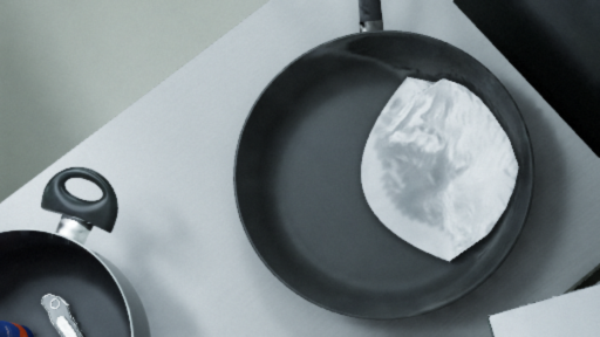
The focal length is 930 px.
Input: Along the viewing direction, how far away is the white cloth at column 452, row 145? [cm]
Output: The white cloth at column 452, row 145 has a depth from the camera of 98.7 cm.
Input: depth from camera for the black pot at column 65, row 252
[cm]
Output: From the viewpoint of this photo, the black pot at column 65, row 252 is 101.4 cm away.
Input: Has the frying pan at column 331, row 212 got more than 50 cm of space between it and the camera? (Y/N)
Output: Y.
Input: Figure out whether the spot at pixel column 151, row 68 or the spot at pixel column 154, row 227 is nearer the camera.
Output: When the spot at pixel column 154, row 227 and the spot at pixel column 151, row 68 are compared by distance to the camera, the closer is the spot at pixel column 154, row 227.
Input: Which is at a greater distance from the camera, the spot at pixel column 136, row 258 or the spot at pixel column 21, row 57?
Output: When the spot at pixel column 136, row 258 and the spot at pixel column 21, row 57 are compared by camera distance, the farther is the spot at pixel column 21, row 57.
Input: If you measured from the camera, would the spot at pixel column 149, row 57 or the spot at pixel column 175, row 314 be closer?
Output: The spot at pixel column 149, row 57 and the spot at pixel column 175, row 314 differ in depth, and the closer of them is the spot at pixel column 175, row 314.
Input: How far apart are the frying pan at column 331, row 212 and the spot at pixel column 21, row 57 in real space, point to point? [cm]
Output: The direct distance between the frying pan at column 331, row 212 and the spot at pixel column 21, row 57 works out to 135.1 cm.
